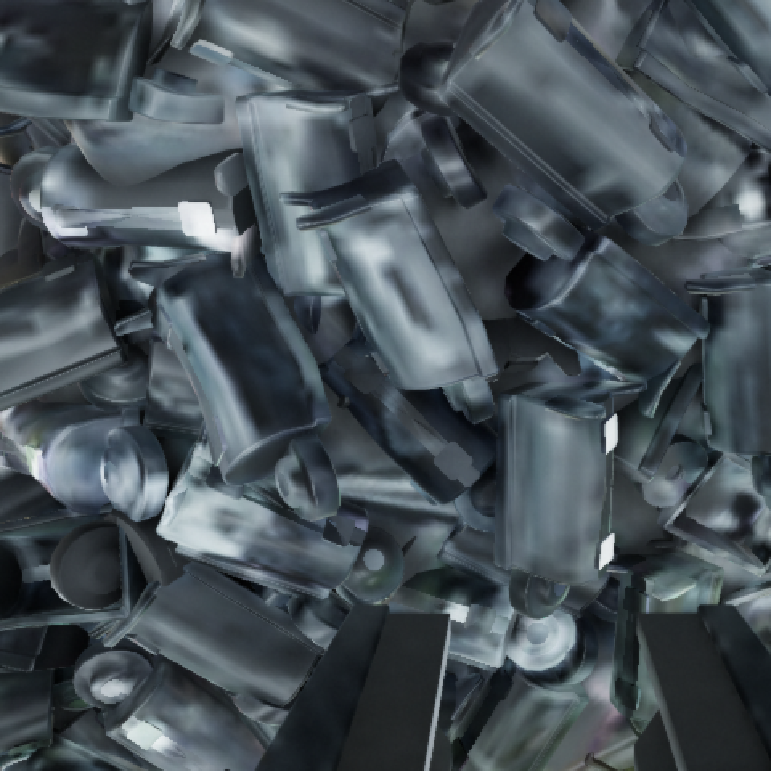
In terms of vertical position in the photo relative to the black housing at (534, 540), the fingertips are further down.
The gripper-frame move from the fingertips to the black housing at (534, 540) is 0 cm left, 1 cm up and 2 cm forward.
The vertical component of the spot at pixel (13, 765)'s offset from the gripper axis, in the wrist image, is 3 cm down.
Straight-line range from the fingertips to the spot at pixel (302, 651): 4 cm.
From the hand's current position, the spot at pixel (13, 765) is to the left.
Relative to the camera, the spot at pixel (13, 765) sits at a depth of 16 cm.
